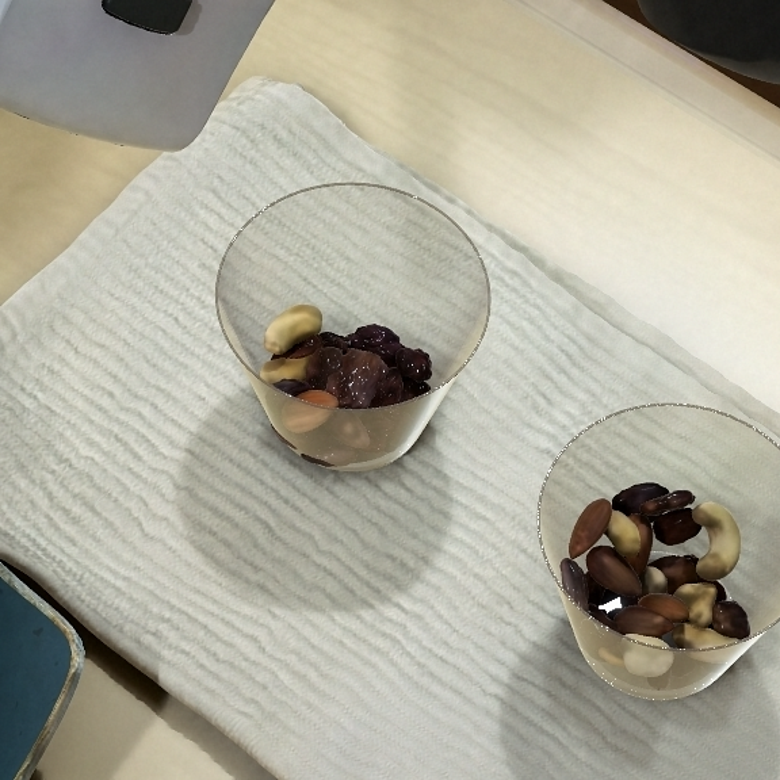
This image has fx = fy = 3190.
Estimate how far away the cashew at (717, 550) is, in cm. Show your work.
Physical size ~ 2.5 cm
Opposite edges: (714, 502), (720, 579)
Size in pixels = sqrt((720 - 714)**2 + (579 - 502)**2) = 77 px
Depth = focal length * physical size / size in pixels = 3190 * 2.5 / 77 = 103.6 cm
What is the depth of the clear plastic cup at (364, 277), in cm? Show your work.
Physical size ~ 8.9 cm
Opposite edges: (269, 421), (419, 197)
Size in pixels = sqrt((419 - 269)**2 + (421 - 197)**2) = 270 px
Depth = focal length * physical size / size in pixels = 3190 * 8.9 / 270 = 105.2 cm
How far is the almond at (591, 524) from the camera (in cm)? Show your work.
Physical size ~ 2.2 cm
Opposite edges: (571, 559), (606, 499)
Size in pixels = sqrt((606 - 571)**2 + (559 - 499)**2) = 69 px
Depth = focal length * physical size / size in pixels = 3190 * 2.2 / 69 = 101.7 cm
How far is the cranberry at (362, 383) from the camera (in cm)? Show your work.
Physical size ~ 1.5 cm
Opposite edges: (338, 369), (376, 391)
Size in pixels = sqrt((376 - 338)**2 + (391 - 369)**2) = 44 px
Depth = focal length * physical size / size in pixels = 3190 * 1.5 / 44 = 108.8 cm
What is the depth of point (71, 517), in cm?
105.4
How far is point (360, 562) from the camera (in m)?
1.053
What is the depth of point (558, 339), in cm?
110.5
